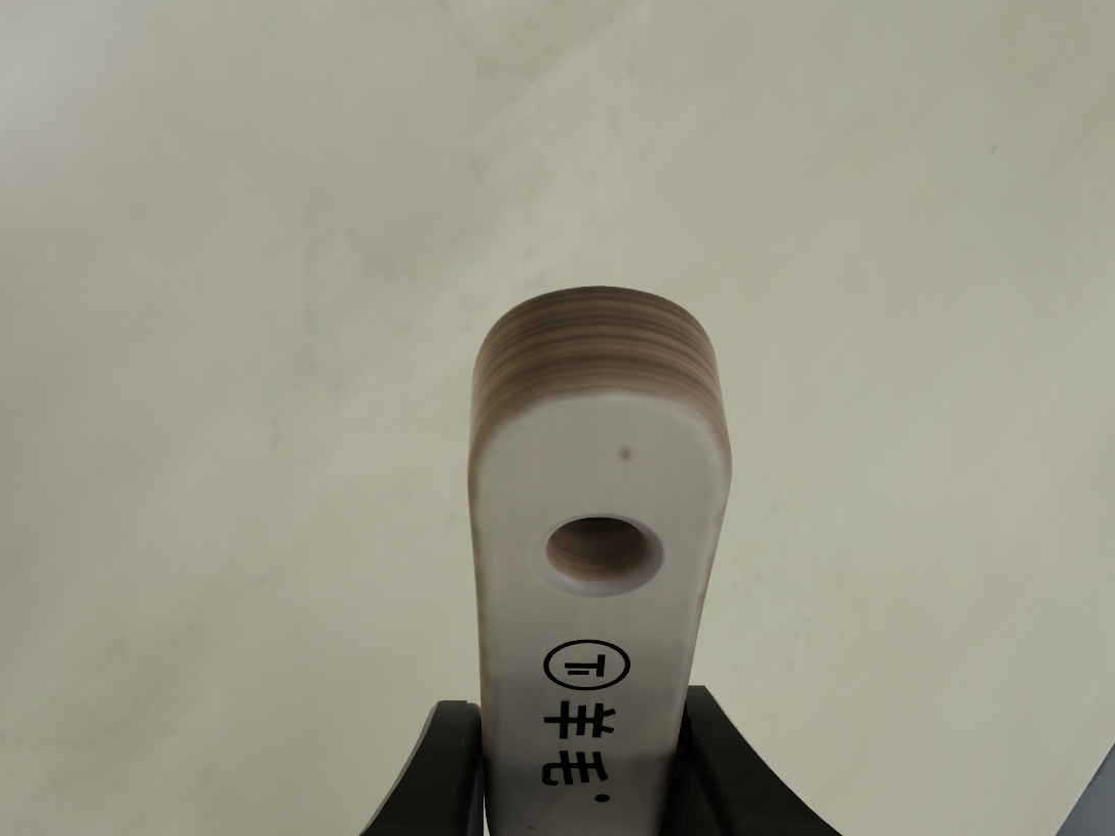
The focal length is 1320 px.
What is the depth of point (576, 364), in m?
0.117
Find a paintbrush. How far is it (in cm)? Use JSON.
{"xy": [629, 399], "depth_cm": 11.6}
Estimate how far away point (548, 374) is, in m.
0.117
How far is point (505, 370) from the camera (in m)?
0.121
